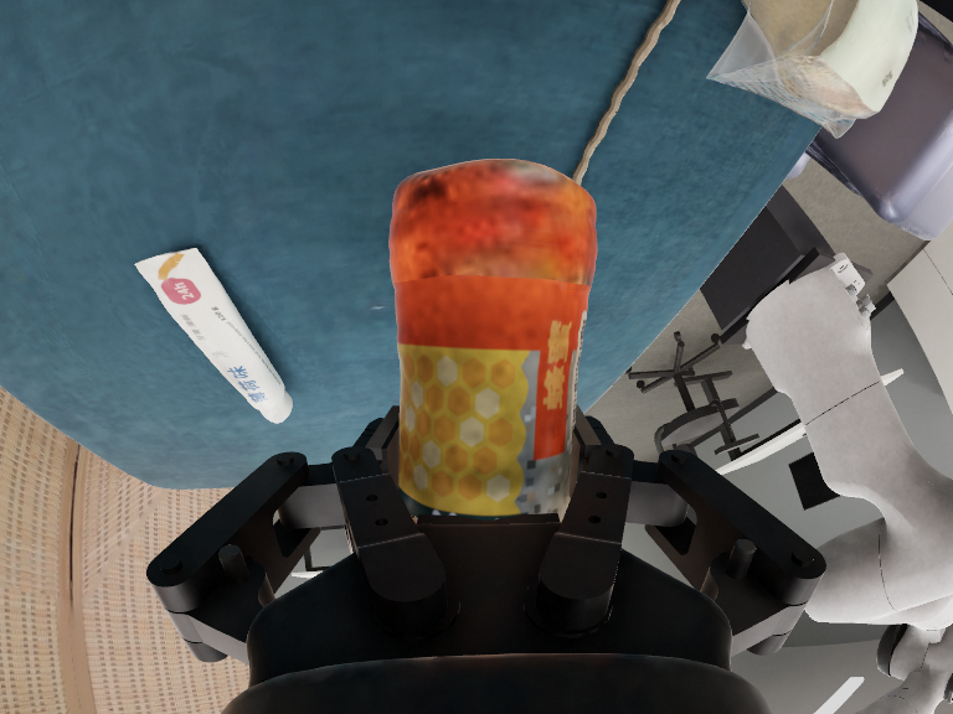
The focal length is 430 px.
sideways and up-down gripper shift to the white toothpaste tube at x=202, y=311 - Left 0.175 m, then up 0.035 m.
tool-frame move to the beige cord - Right 0.074 m, then up 0.165 m, then forward 0.038 m.
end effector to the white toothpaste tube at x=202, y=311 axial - 0.084 m.
